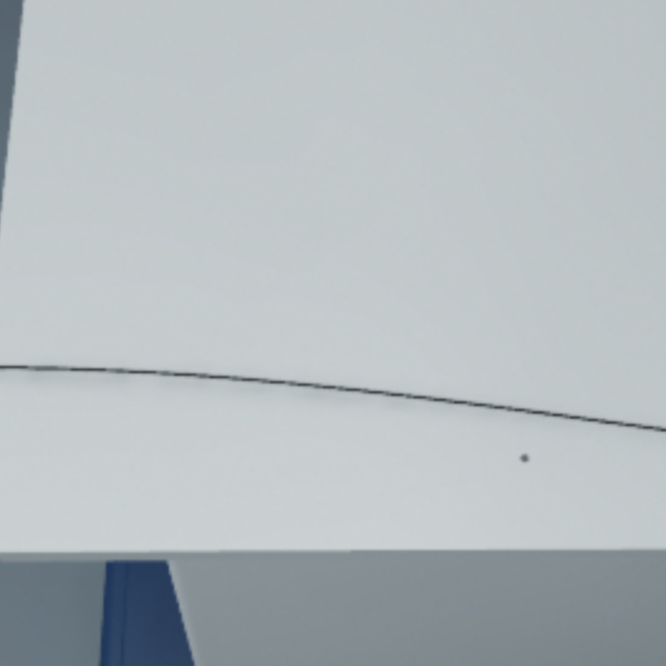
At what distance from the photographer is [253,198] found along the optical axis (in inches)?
49.51

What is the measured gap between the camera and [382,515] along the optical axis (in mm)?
1115

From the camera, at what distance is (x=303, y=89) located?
4.307 ft

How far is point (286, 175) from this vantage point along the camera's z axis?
1.27 meters

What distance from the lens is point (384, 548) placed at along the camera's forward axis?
3.614ft

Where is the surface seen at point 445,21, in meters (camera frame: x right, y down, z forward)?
(0.082, -0.225, 1.349)

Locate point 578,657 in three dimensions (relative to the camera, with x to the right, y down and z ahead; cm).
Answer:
(21.0, 27.7, 154.3)

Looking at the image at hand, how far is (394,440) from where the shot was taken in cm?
114.6

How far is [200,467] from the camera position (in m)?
1.14

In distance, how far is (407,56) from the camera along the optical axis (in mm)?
1329

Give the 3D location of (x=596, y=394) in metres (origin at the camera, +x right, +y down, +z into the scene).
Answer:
(0.168, 0.039, 1.163)

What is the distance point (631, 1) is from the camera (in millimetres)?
1359
